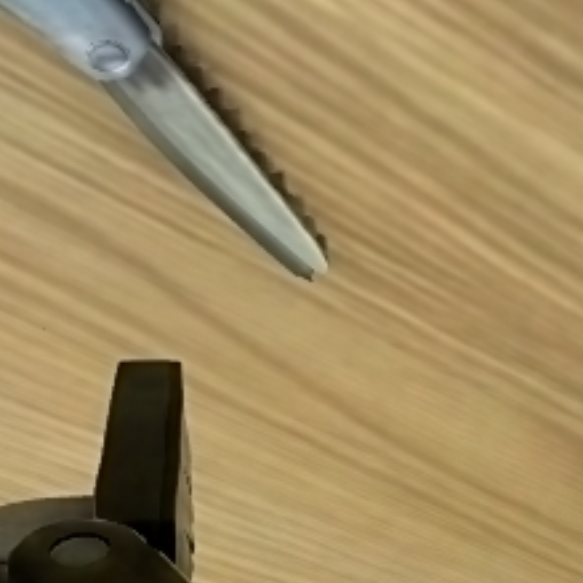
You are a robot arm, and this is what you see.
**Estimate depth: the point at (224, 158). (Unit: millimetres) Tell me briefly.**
317 mm from the camera.

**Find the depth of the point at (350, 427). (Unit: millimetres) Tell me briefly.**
Maybe 423 mm.

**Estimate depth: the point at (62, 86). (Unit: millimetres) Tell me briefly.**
It's 307 mm away.

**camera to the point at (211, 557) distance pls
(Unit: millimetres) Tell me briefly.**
Close to 495 mm.

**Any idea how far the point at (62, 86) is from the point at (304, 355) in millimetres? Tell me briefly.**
115 mm

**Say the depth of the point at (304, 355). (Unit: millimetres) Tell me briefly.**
Looks like 392 mm.

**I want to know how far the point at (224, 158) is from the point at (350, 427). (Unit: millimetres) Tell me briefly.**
129 mm

